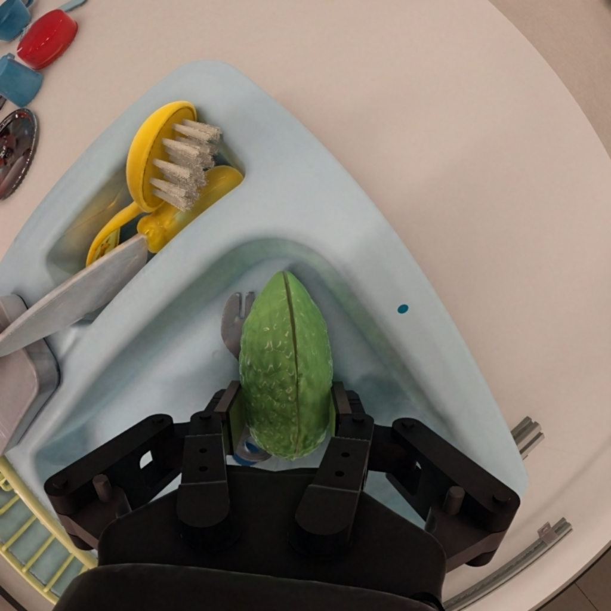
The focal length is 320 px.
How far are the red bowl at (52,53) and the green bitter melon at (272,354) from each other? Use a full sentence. The real-world distance between the red bowl at (52,53) and the green bitter melon at (272,354) is approximately 362 mm.
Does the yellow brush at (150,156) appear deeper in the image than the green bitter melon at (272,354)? no
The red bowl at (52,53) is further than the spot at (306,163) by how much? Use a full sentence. From the viewpoint, the red bowl at (52,53) is farther than the spot at (306,163) by approximately 66 mm.
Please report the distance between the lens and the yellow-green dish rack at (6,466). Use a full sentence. The distance from the camera to the yellow-green dish rack at (6,466) comes out to 109 mm.
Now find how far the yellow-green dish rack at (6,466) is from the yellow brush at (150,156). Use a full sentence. The estimated distance from the yellow-green dish rack at (6,466) to the yellow brush at (150,156) is 193 mm.
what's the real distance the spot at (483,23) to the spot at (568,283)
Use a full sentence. The spot at (483,23) and the spot at (568,283) sit about 258 mm from each other.
